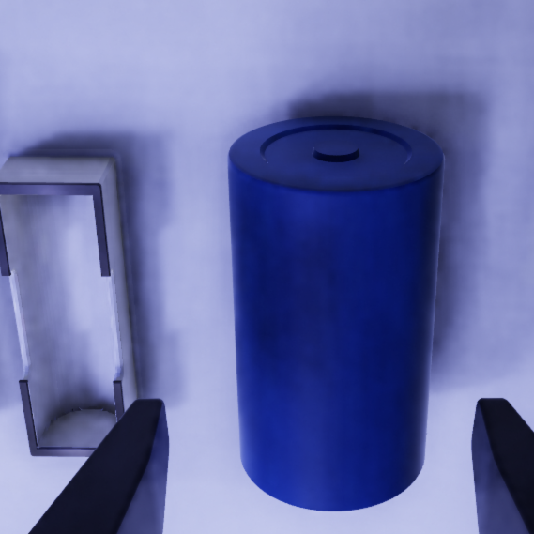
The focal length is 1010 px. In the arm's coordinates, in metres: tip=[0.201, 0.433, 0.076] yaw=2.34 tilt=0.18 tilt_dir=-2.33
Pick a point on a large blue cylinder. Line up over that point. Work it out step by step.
Large blue cylinder: pixel (299, 251)
Going straight down, the gripper lands at: (320, 395)
Offset right in the picture ~ -0.003 m
Offset up in the picture ~ 0.024 m
Picture right, in the arm's axes = (cos(yaw), sin(yaw)) = (cos(2.34), sin(2.34)) = (-0.696, 0.718)
Picture up, in the arm's axes = (-sin(yaw), cos(yaw)) = (-0.718, -0.696)
Move = offset right * picture right + offset up * picture up = -0.003 * (-0.696, 0.718) + 0.024 * (-0.718, -0.696) = (-0.015, -0.019) m
New position = tip + move = (0.201, 0.433) + (-0.015, -0.019) = (0.186, 0.414) m
Distance to move = sqrt((-0.015)**2 + (-0.019)**2) = 0.024 m
Lined up before moving (within 0.02 m)? 0.024 >= 0.02, so no
